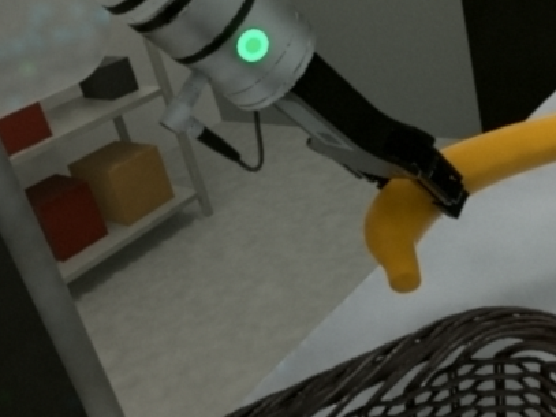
distance camera pixel (167,267) Approx. 2.23 m.
Which is the more faraway one, pixel (228,380) or the yellow banana near (518,155)? Pixel (228,380).
Which is closer to where the photo was taken from, pixel (82,312) or pixel (500,175)? Pixel (500,175).
What's the distance between pixel (82,312) and the yellow banana near (518,155)? Approx. 1.92 m.
How much distance lies between pixel (500,175) and pixel (181,297), point to point? Approx. 1.72 m.
Please tell me the depth of pixel (141,93) as seen from the camera. Approx. 2.26 m.
